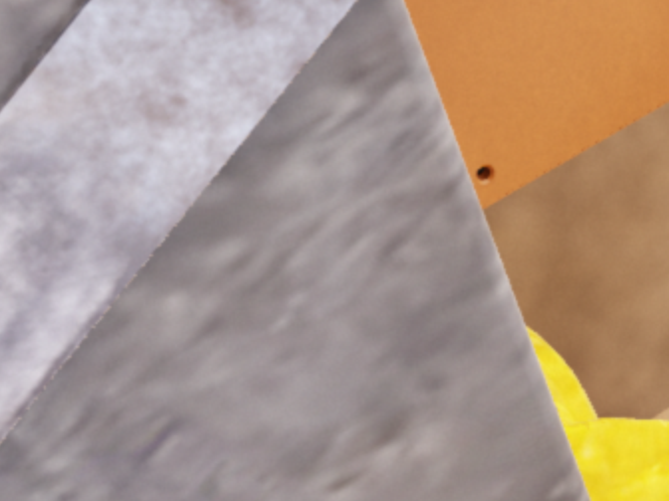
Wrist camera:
(1) Is it more than 310 millimeters from the camera to the flat metal strip at (68, 231)? True or false?
Solution: False
(2) Which is nearer to the camera, would you say: pixel (658, 80) or pixel (154, 189)?
Solution: Pixel (154, 189)
(3) Estimate depth: pixel (40, 500).
Solution: Approximately 185 millimeters
(4) What distance is pixel (102, 480) from the camera at?
Solution: Approximately 187 millimeters
(5) distance from camera to pixel (616, 390)?
Solution: Approximately 1305 millimeters
(6) How far apart, point to point, are the flat metal strip at (68, 231) and pixel (40, 500)?
Solution: Approximately 41 millimeters
(7) At what distance from the camera does pixel (142, 426) appear?
Solution: Approximately 186 millimeters
(8) Estimate the distance from the camera to pixel (417, 408).
Solution: Approximately 202 millimeters
